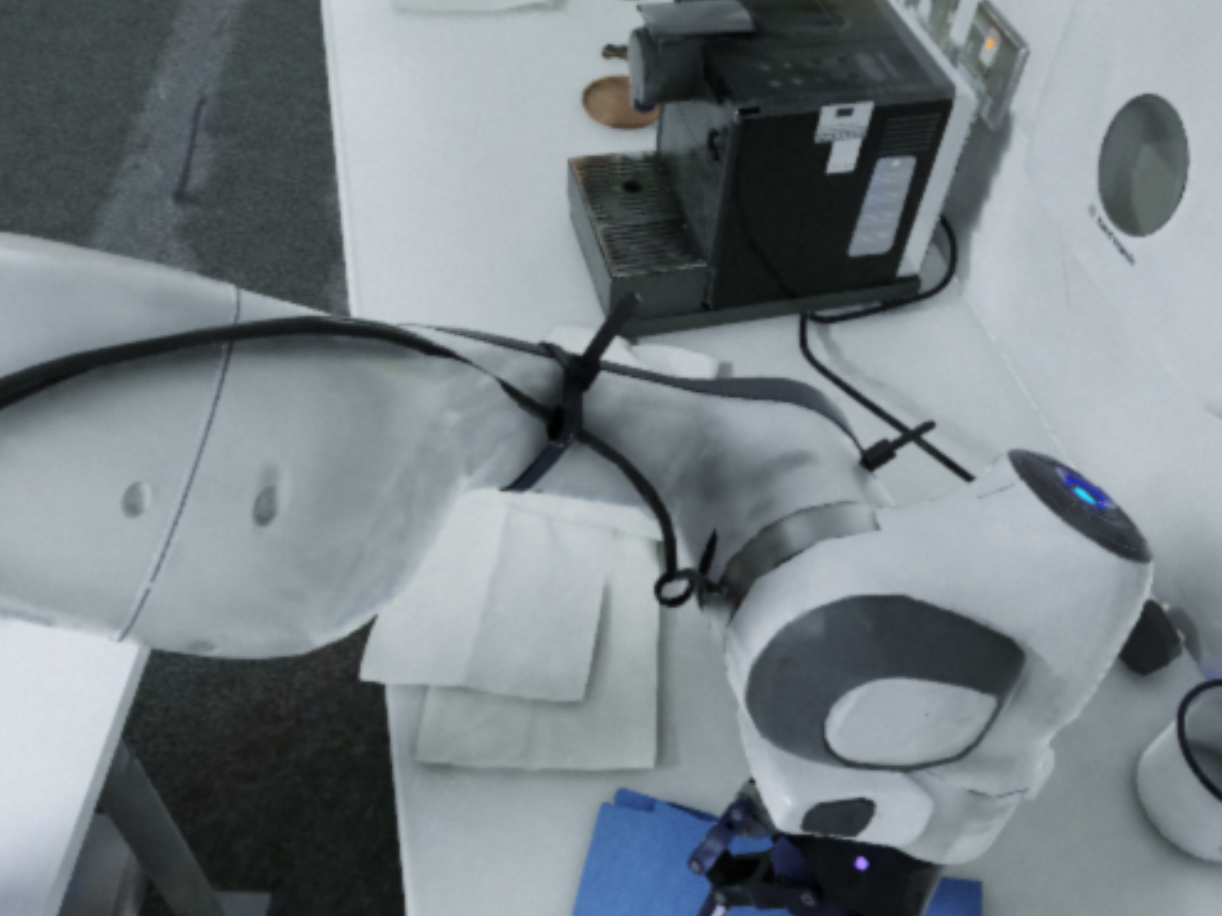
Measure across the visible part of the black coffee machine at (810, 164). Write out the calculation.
Physical size ≈ 25.2 cm
Endpoints: (659, 159), (932, 169)
Apparent size = √((932 - 659)² + (169 - 159)²) = 273 px
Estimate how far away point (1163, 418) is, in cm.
82.4
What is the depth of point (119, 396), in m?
0.286
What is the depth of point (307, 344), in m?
0.326
